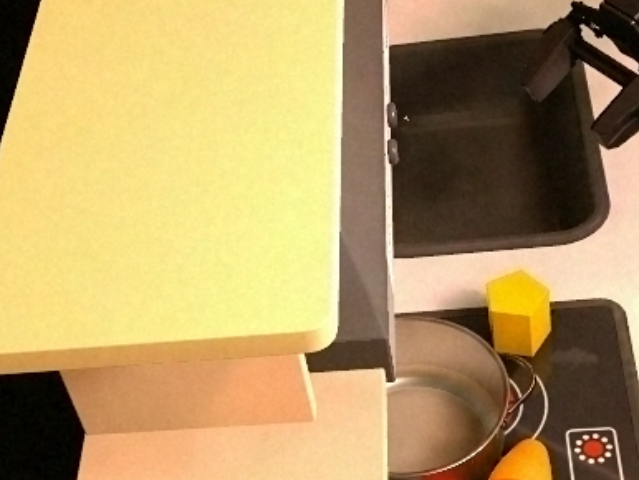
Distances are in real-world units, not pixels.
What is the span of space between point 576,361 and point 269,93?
18.08 inches

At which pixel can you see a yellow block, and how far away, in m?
(514, 326), 0.882 m

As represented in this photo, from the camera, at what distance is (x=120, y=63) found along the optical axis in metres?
0.514

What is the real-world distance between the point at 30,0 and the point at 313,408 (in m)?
1.870

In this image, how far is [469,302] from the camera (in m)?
0.943

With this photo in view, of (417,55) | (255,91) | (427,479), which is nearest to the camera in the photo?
(255,91)

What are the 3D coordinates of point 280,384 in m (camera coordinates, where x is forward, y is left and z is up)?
(0.538, 0.015, -0.056)

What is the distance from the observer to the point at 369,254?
580 mm

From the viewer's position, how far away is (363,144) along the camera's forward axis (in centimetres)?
62.6

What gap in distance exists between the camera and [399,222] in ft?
3.567

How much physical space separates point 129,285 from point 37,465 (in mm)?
1220

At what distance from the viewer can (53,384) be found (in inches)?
66.13

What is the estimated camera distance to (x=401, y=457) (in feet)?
2.807

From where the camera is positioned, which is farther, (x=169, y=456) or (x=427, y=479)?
(x=427, y=479)

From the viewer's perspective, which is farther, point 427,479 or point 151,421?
point 427,479

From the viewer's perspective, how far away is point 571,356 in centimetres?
89.4

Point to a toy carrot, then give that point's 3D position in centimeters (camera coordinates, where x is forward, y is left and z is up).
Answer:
[528,474], at (79.3, -11.7, -13.2)

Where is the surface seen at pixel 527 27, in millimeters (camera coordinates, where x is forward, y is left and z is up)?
(1146, -169, 173)

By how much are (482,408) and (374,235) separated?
1.019 feet
